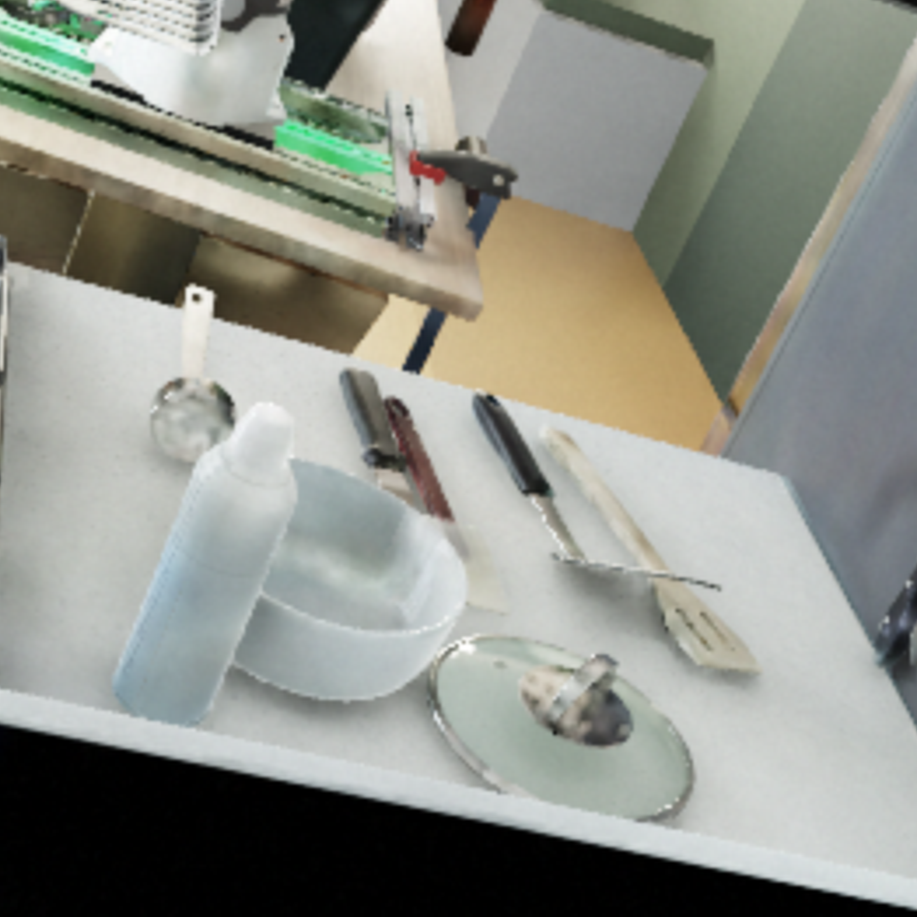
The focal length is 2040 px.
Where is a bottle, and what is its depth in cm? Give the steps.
Location: (250, 512)
Edges: (157, 568), (251, 605)
Apparent size = sqrt((251 - 157)**2 + (605 - 568)**2) = 101 px
True size ~ 5.4 cm
Depth = focal length * true size / apparent size = 2040 * 5.4 / 101 = 109.1 cm
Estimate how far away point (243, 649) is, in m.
1.162
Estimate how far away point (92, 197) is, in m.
1.771
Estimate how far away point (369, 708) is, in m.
1.206
